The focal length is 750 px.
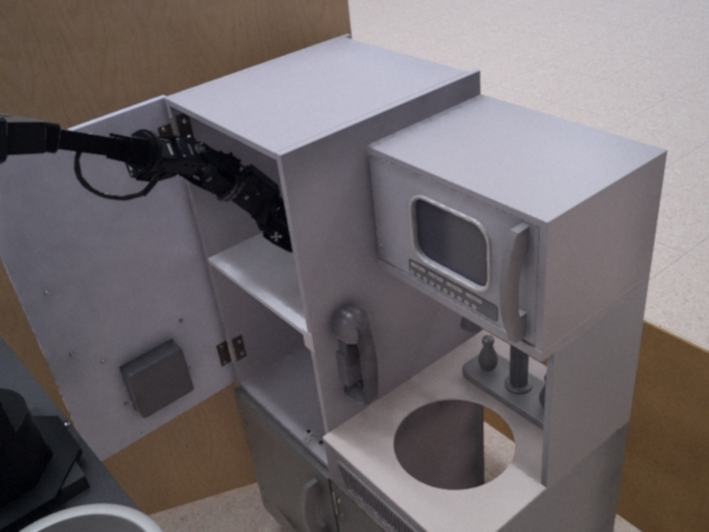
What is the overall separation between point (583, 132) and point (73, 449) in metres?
0.630

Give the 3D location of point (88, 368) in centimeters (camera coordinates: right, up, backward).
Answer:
(-36.1, -13.8, -101.4)

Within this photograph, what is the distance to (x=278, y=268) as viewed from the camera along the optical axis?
3.331 feet

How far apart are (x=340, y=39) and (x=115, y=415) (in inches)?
24.52

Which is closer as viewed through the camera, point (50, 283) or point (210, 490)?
point (50, 283)

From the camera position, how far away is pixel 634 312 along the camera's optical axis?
83.9cm

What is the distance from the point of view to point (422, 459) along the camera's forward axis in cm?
114.9

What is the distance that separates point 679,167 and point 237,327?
1.783 m

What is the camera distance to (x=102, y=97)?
102.5cm

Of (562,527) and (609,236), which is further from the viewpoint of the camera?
(562,527)

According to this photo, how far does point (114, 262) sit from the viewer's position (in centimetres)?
98.0

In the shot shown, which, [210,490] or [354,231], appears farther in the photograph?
[210,490]

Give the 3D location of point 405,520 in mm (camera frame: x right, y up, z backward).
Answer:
(60, -297, -874)

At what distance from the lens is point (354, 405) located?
0.991 metres

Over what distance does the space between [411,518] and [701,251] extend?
146.1 cm

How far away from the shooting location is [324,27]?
106.4 centimetres

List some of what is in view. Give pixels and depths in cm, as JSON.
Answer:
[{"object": "microwave door", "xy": [425, 230], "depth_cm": 81.5}, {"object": "gray toy phone handset", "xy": [351, 314], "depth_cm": 88.3}]

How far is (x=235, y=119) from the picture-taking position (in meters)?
0.846
